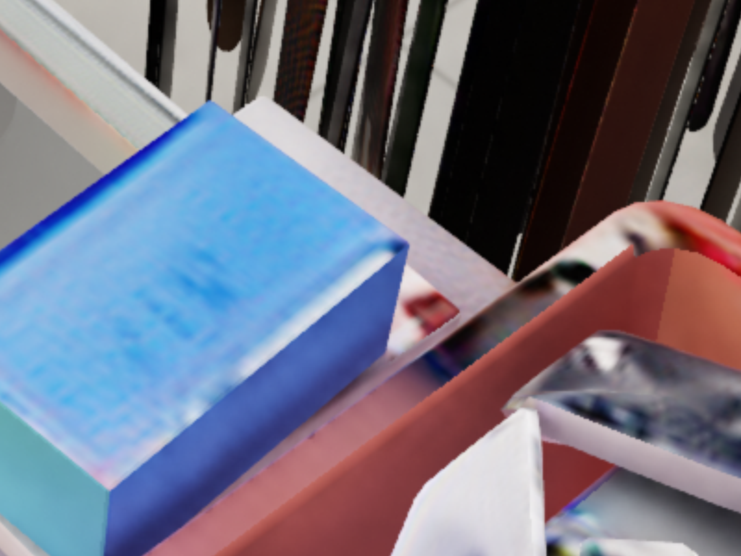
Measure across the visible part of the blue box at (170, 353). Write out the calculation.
Real span ~ 10.5 cm
Edges: (50, 213), (260, 459)
Span in pixels = sqrt((260 - 50)**2 + (459 - 213)**2) = 323 px
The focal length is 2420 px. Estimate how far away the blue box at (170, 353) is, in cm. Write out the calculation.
Depth = focal length * real span / span in pixels = 2420 * 10.5 / 323 = 78.7 cm
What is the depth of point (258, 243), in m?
0.785
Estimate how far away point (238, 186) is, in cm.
80.1
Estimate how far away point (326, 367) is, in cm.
79.7
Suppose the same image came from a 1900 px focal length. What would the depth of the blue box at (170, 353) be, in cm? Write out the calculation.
Depth = focal length * real span / span in pixels = 1900 * 10.5 / 323 = 61.8 cm
